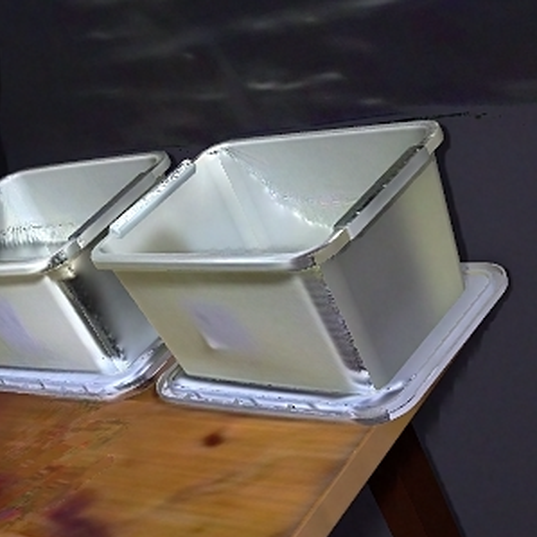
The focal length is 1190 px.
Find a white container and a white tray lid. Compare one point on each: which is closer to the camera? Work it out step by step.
White container: pixel (273, 246), depth ≈ 97.7 cm
White tray lid: pixel (290, 399), depth ≈ 83.9 cm
Comparison: 83.9 < 97.7
Closer to the camera: white tray lid
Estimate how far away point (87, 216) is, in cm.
110.0
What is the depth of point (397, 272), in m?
0.791
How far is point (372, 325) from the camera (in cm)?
77.8
